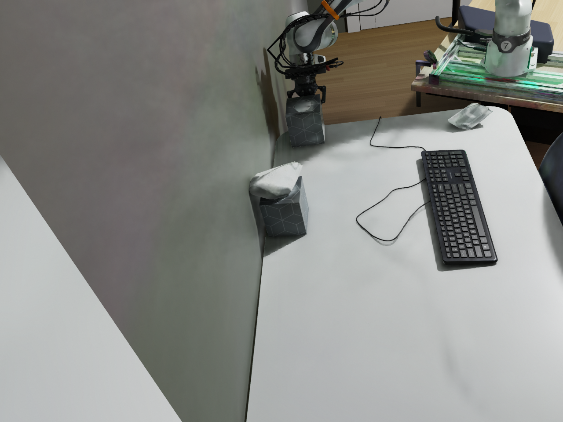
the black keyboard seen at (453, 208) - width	14 cm
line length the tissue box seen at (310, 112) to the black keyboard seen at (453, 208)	57 cm
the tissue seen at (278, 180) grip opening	8 cm
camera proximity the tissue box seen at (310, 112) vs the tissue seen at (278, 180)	the tissue
